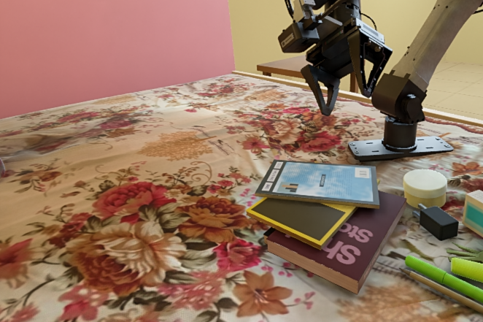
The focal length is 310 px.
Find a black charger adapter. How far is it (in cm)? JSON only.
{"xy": [444, 229], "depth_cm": 40.2}
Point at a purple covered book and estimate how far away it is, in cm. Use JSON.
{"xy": [357, 234], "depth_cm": 38.5}
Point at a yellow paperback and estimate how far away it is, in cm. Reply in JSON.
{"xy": [324, 218], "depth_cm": 40.5}
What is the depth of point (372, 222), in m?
0.405
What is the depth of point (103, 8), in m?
1.109
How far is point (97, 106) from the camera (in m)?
1.025
